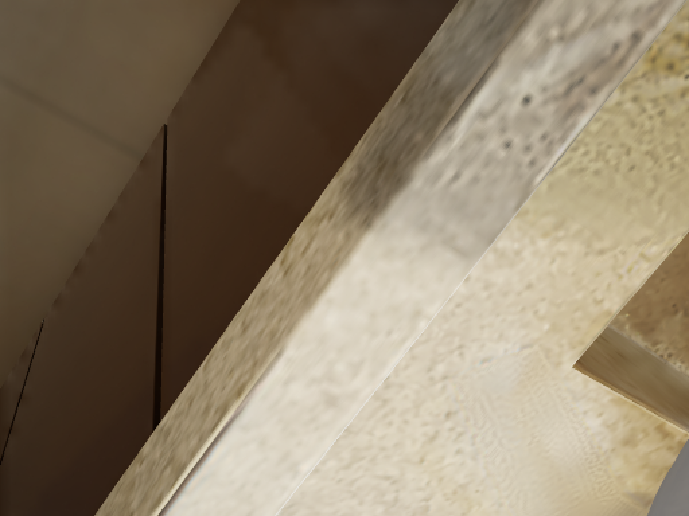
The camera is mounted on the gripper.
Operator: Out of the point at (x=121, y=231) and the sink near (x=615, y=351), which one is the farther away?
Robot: point at (x=121, y=231)
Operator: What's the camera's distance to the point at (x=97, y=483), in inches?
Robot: 21.5
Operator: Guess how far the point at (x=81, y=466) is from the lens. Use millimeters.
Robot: 605
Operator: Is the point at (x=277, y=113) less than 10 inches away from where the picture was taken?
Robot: No.
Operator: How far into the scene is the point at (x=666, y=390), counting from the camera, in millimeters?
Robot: 454
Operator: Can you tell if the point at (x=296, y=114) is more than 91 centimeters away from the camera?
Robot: No.
